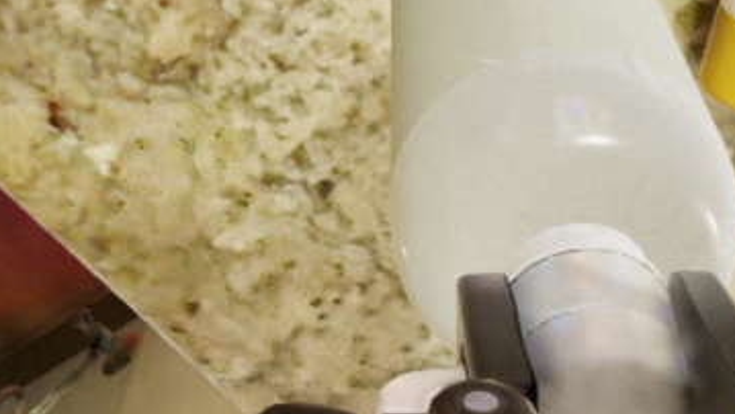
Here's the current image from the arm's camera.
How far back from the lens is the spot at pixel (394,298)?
41.3 cm.

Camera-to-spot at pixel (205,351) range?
43.0 cm.

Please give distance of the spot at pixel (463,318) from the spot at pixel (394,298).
26.1 cm.

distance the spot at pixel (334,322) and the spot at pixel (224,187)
7.0 cm.

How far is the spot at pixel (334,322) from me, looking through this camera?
42.0 cm.

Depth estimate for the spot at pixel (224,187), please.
38.7 cm.

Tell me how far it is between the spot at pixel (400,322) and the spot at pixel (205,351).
7.6 cm.

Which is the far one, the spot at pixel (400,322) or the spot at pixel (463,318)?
The spot at pixel (400,322).

